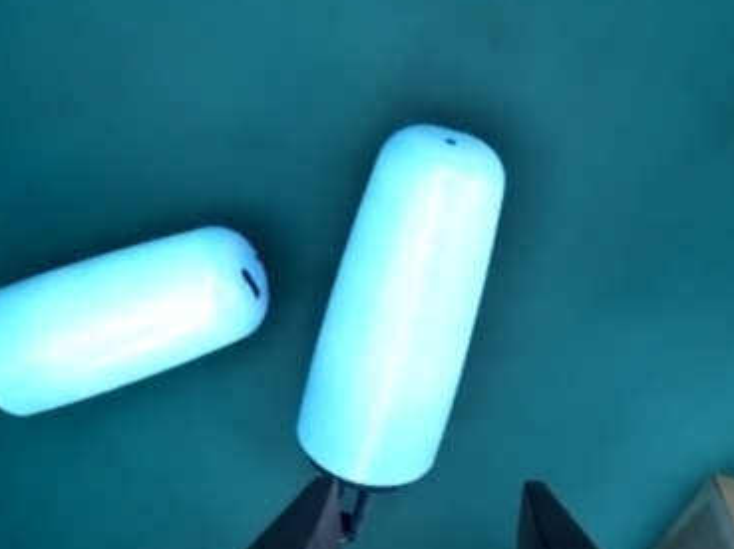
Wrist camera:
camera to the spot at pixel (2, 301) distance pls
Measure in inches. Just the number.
8.0
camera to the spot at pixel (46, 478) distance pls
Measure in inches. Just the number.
10.8
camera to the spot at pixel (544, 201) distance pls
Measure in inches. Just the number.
7.6
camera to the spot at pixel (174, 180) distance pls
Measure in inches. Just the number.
8.1
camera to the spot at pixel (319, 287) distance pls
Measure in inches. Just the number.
8.4
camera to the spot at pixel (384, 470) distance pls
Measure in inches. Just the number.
7.5
